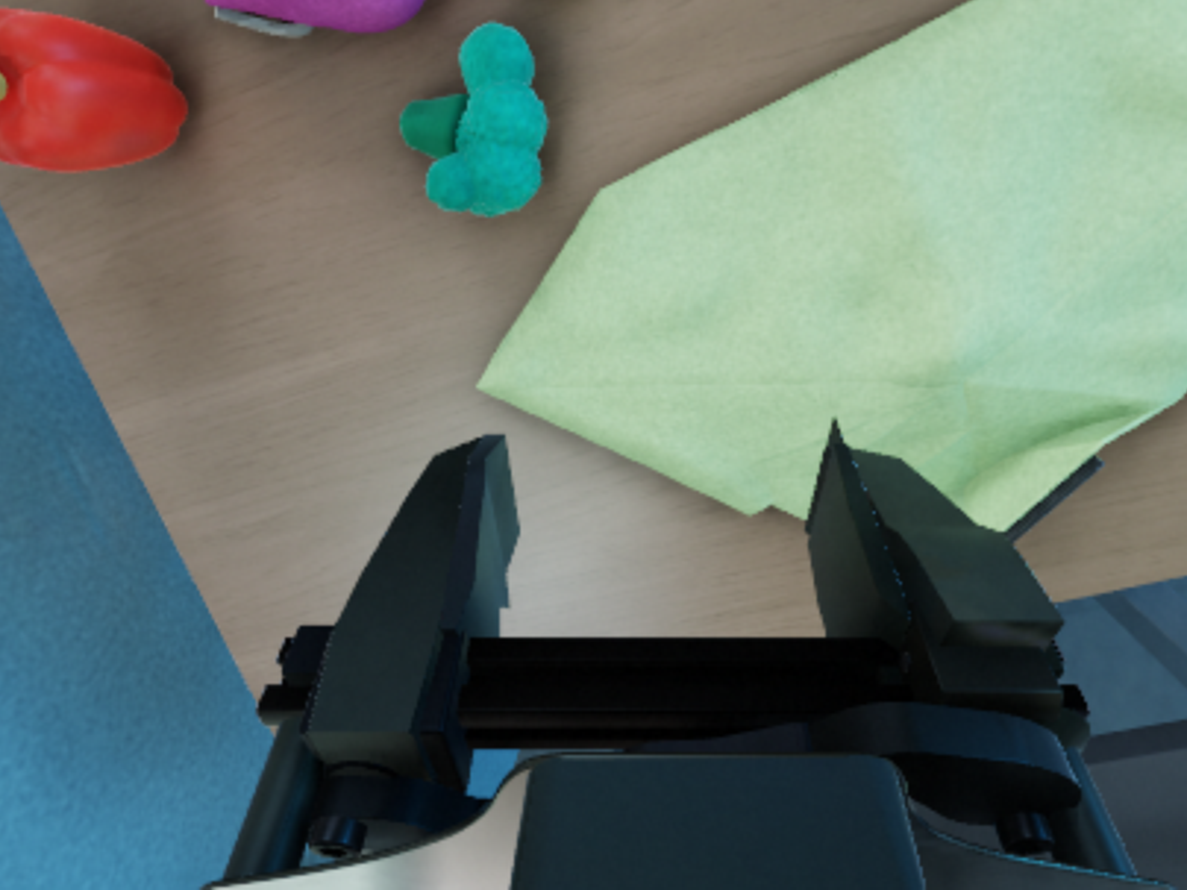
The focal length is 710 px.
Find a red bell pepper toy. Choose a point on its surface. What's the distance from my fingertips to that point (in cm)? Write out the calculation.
Where the fingertips would meet: at (662, 487), depth ≈ 12.3 cm
Red bell pepper toy: at (30, 74), depth ≈ 20.9 cm
Forward = object depth - fingertip depth = 20.9 - 12.3 = 8.6 cm
Right of the fingertips ≈ -18.1 cm
Down from the fingertips ≈ -11.3 cm
Distance = sqrt(forward^2 + right^2 + down^2) = sqrt(8.6^2 + (-18.1)^2 + (-11.3)^2) = 23.0 cm
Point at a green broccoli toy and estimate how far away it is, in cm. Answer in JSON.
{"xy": [477, 148], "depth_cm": 22.3}
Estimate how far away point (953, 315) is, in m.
0.22
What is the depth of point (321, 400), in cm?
28.7
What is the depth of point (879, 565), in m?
0.09
